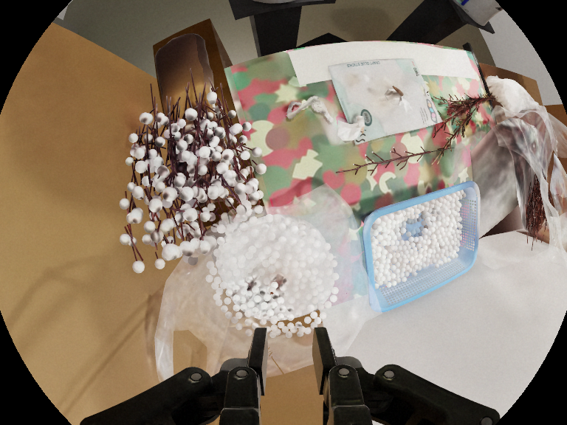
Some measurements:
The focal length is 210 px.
Starting from the current fingertip position, how should the arm move in the gripper frame to reach the crumpled white scrap at pixel x=345, y=128? Measure in m. A rough figure will do. Positive means right and down and forward.
[+0.10, -0.21, +0.20]
The gripper should point straight at the blue plastic basket at pixel x=472, y=188. How far must it move in each in-plane direction? Measure in m. A rough figure will do. Count right and down as positive.
[+0.36, -0.12]
How much distance separates the camera from the blue plastic basket at pixel x=472, y=188? Measure in m. A rough figure will do.
0.28
I want to know the distance between the gripper fingertips and the flat rectangular glue packaging at pixel x=380, y=102. Measure in m. A rough figure will do.
0.37
Give me the range from the camera to pixel x=60, y=185. Measure in m. A rough figure will do.
0.13
